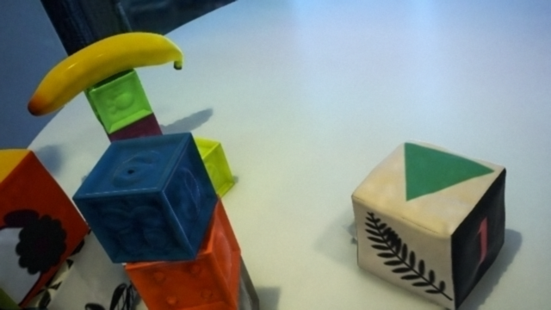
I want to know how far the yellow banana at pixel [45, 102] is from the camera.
about 0.524 metres
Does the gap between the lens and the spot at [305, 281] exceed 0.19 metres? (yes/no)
yes
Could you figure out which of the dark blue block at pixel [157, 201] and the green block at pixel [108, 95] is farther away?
the green block
